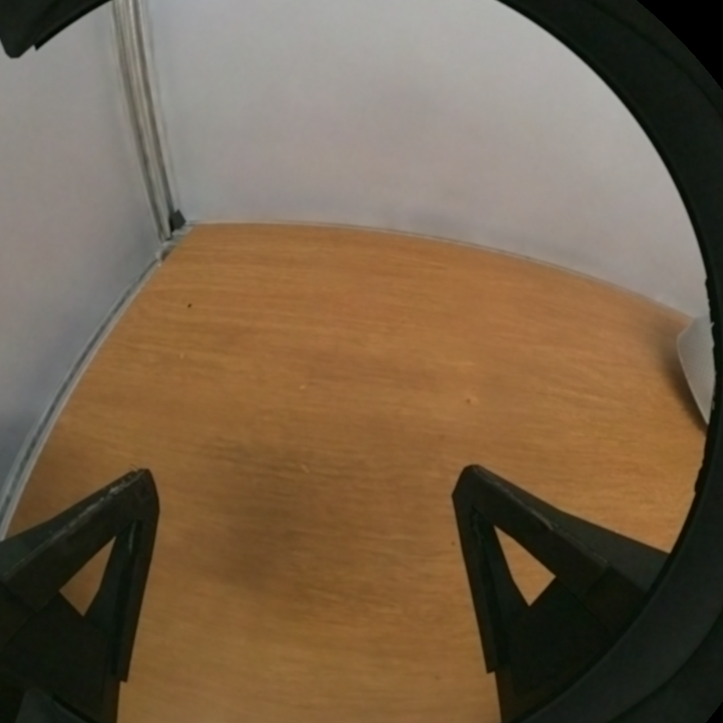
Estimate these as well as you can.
The z-distance from the camera to the point at (158, 459) is 0.191 meters.
As for the point at (58, 233) and the point at (58, 619), the farther away is the point at (58, 233).
The distance between the camera and the point at (353, 340) comes out to 0.278 meters.
The point at (612, 377) lies at roughly 0.291 meters from the camera.
The distance between the camera and the point at (561, 432) comes out to 0.240 meters.
In this image, the depth of the point at (40, 406) is roughly 0.241 meters.
Measured in 3D, the distance from the point at (40, 406) to the point at (58, 619) is 0.329 meters.
